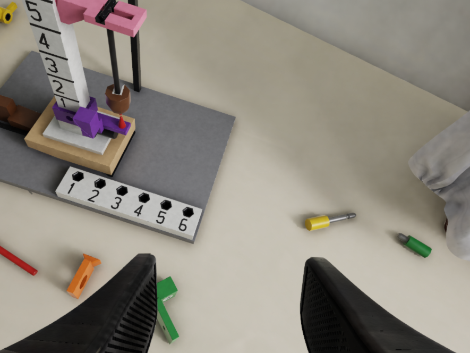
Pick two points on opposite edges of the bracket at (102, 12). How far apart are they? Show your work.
Actual size ≈ 6.6 cm
Edges: (57, 4), (144, 21)
Apparent size = √((144 - 57)² + (21 - 4)²) = 89 px
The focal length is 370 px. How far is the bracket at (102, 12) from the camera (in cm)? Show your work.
Depth = focal length × actual size / apparent size = 370 × 6.6 / 89 = 27.4 cm
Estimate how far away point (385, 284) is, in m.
0.437
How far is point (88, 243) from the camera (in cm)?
40.4
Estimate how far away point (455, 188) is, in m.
0.415
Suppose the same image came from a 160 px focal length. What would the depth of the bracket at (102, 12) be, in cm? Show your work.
Depth = focal length × actual size / apparent size = 160 × 6.6 / 89 = 11.9 cm
